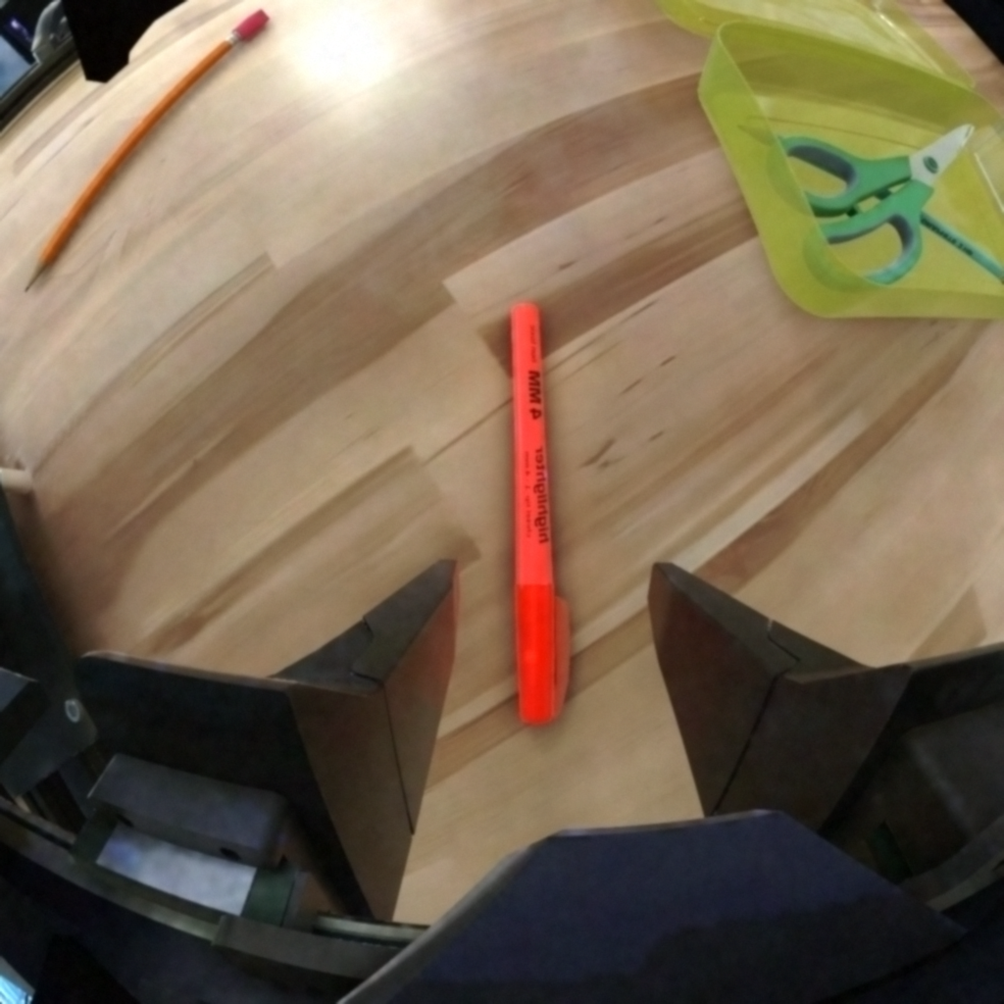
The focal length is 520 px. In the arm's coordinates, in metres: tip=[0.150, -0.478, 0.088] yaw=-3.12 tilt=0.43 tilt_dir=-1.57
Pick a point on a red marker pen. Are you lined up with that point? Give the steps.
Red marker pen: at (527, 432)
Going straight down, the gripper lands at: (540, 570)
Error right in the picture ≈ -0.004 m
Error up in the picture ≈ 0.042 m
Picture right, in the arm's axes = (cos(yaw), sin(yaw)) = (cos(-3.12), sin(-3.12)) = (-1.000, -0.022)
Picture up, in the arm's axes = (-sin(yaw), cos(yaw)) = (0.022, -1.000)
Move = error right · picture right + error up · picture up = -0.004 · (-1.000, -0.022) + 0.042 · (0.022, -1.000) = (0.005, -0.042) m
Goal = tip + move = (0.150, -0.478) + (0.005, -0.042) = (0.155, -0.520) m
Length of the move = √(0.005² + (-0.042)²) = 0.042 m
Lined up (within 0.02 m)? 0.042 ≥ 0.02, so no
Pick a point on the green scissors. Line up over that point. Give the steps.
Green scissors: at (929, 162)
Going straight down, the gripper lands at: (540, 570)
Error right in the picture ≈ 0.194 m
Error up in the picture ≈ 0.190 m
Picture right, in the arm's axes = (cos(yaw), sin(yaw)) = (cos(-3.12), sin(-3.12)) = (-1.000, -0.022)
Picture up, in the arm's axes = (-sin(yaw), cos(yaw)) = (0.022, -1.000)
Move = error right · picture right + error up · picture up = 0.194 · (-1.000, -0.022) + 0.190 · (0.022, -1.000) = (-0.190, -0.194) m
Goal = tip + move = (0.150, -0.478) + (-0.190, -0.194) = (-0.040, -0.672) m
Length of the move = √((-0.190)² + (-0.194)²) = 0.272 m
Lined up to begin with (within 0.02 m)? 0.272 ≥ 0.02, so no
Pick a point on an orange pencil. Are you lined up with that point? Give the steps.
Orange pencil: at (140, 131)
Going straight down, the gripper lands at: (540, 570)
Error right in the picture ≈ -0.199 m
Error up in the picture ≈ 0.205 m
Picture right, in the arm's axes = (cos(yaw), sin(yaw)) = (cos(-3.12), sin(-3.12)) = (-1.000, -0.022)
Picture up, in the arm's axes = (-sin(yaw), cos(yaw)) = (0.022, -1.000)
Move = error right · picture right + error up · picture up = -0.199 · (-1.000, -0.022) + 0.205 · (0.022, -1.000) = (0.204, -0.201) m
Goal = tip + move = (0.150, -0.478) + (0.204, -0.201) = (0.354, -0.679) m
Length of the move = √(0.204² + (-0.201)²) = 0.286 m
Lined up (within 0.02 m)? 0.286 ≥ 0.02, so no
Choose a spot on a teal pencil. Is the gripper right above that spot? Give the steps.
Teal pencil: at (989, 267)
Going straight down, the gripper lands at: (540, 570)
Error right in the picture ≈ 0.239 m
Error up in the picture ≈ 0.147 m
Picture right, in the arm's axes = (cos(yaw), sin(yaw)) = (cos(-3.12), sin(-3.12)) = (-1.000, -0.022)
Picture up, in the arm's axes = (-sin(yaw), cos(yaw)) = (0.022, -1.000)
Move = error right · picture right + error up · picture up = 0.239 · (-1.000, -0.022) + 0.147 · (0.022, -1.000) = (-0.236, -0.152) m
Goal = tip + move = (0.150, -0.478) + (-0.236, -0.152) = (-0.086, -0.630) m
Length of the move = √((-0.236)² + (-0.152)²) = 0.281 m
Lined up (within 0.02 m)? 0.281 ≥ 0.02, so no
